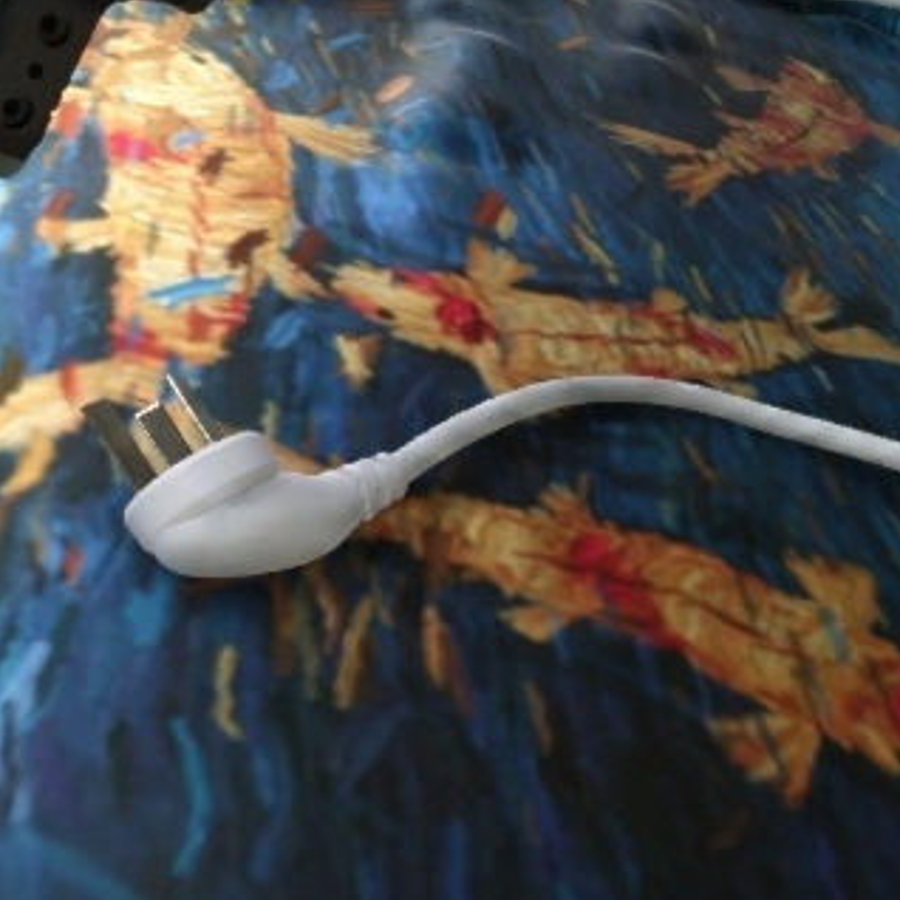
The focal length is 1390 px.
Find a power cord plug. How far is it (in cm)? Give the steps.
Position in the image: (267, 519)
Edges: (194, 577), (249, 433)
Apparent size = sqrt((249 - 194)^2 + (577 - 433)^2) = 154 px
True size ≈ 3.1 cm
Depth = focal length * true size / apparent size = 1390 * 3.1 / 154 = 28.0 cm
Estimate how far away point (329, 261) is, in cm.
39.0
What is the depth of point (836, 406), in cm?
41.1
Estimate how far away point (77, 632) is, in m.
0.265
